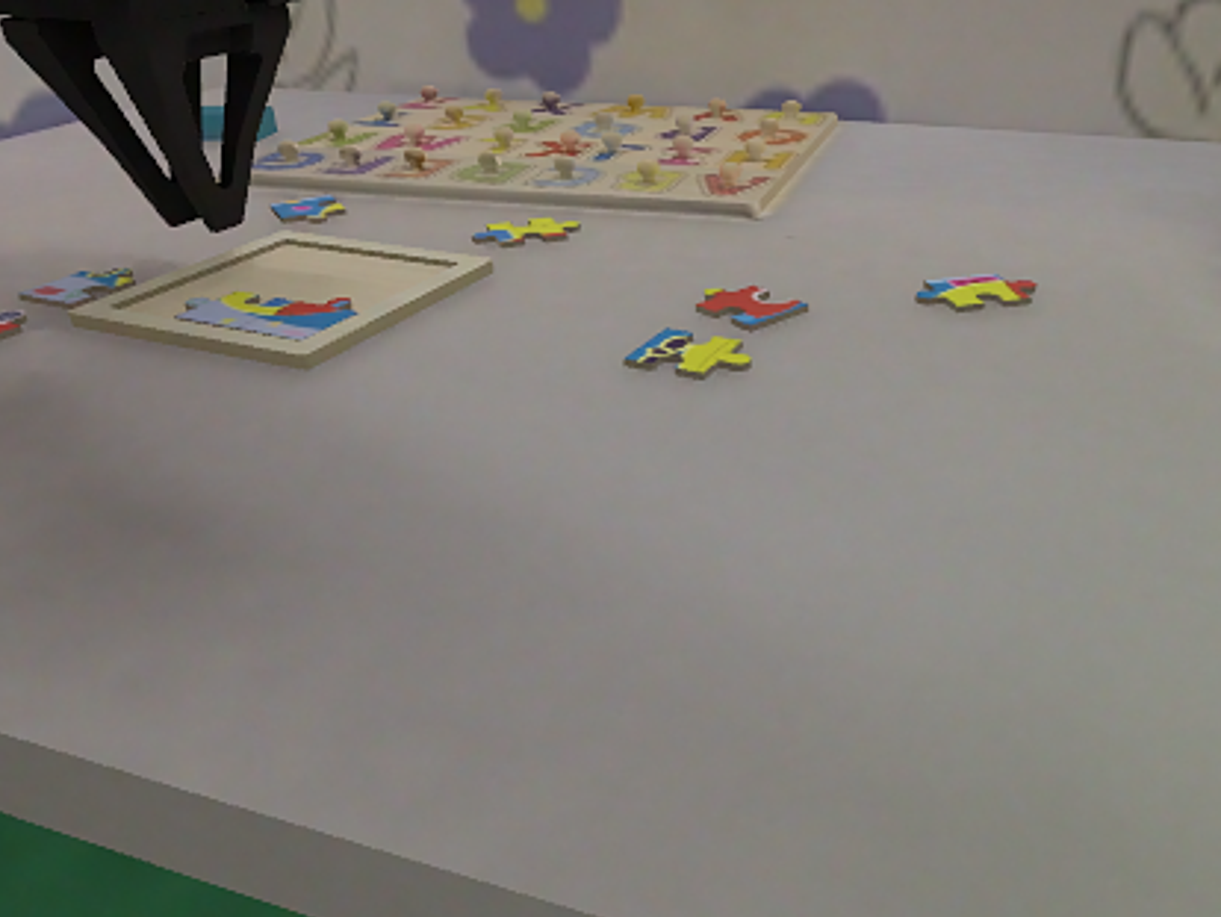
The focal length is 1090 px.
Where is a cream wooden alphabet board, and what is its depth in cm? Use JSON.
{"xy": [529, 163], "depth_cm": 55.6}
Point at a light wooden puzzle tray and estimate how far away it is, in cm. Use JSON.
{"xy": [393, 296], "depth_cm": 39.0}
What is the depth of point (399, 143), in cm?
60.1
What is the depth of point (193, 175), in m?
0.38
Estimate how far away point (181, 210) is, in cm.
40.5
